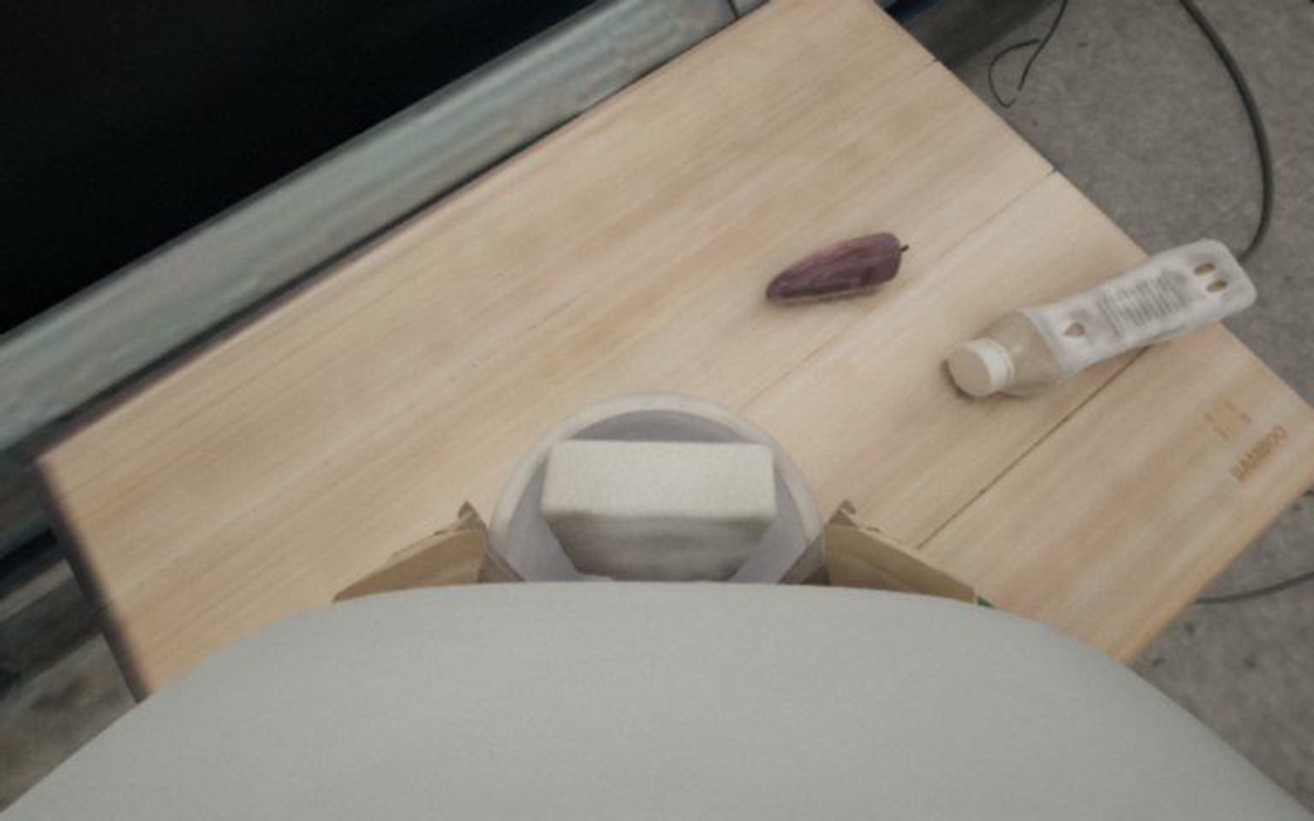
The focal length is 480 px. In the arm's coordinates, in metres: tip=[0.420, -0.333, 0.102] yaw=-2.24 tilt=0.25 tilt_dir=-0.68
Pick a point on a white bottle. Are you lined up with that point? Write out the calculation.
White bottle: at (1061, 341)
Spot straight below the gripper: (656, 537)
Offset right in the image ≈ 0.274 m
Offset up in the image ≈ 0.126 m
Image right, in the arm's axes = (cos(yaw), sin(yaw)) = (cos(-2.24), sin(-2.24)) = (-0.620, -0.784)
Image up, in the arm's axes = (-sin(yaw), cos(yaw)) = (0.784, -0.620)
Move = offset right × image right + offset up × image up = 0.274 × (-0.620, -0.784) + 0.126 × (0.784, -0.620) = (-0.071, -0.293) m
Goal = tip + move = (0.420, -0.333) + (-0.071, -0.293) = (0.349, -0.626) m
Distance to move = √((-0.071)² + (-0.293)²) = 0.301 m
Lined up (within 0.02 m)? 0.301 ≥ 0.02, so no
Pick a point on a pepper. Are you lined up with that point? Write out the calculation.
Pepper: at (868, 267)
Spot straight below the gripper: (656, 537)
Offset right in the image ≈ 0.160 m
Offset up in the image ≈ 0.194 m
Image right, in the arm's axes = (cos(yaw), sin(yaw)) = (cos(-2.24), sin(-2.24)) = (-0.620, -0.784)
Image up, in the arm's axes = (-sin(yaw), cos(yaw)) = (0.784, -0.620)
Move = offset right × image right + offset up × image up = 0.160 × (-0.620, -0.784) + 0.194 × (0.784, -0.620) = (0.053, -0.246) m
Goal = tip + move = (0.420, -0.333) + (0.053, -0.246) = (0.473, -0.579) m
Distance to move = √(0.053² + (-0.246)²) = 0.252 m
Lined up (within 0.02 m)? 0.252 ≥ 0.02, so no
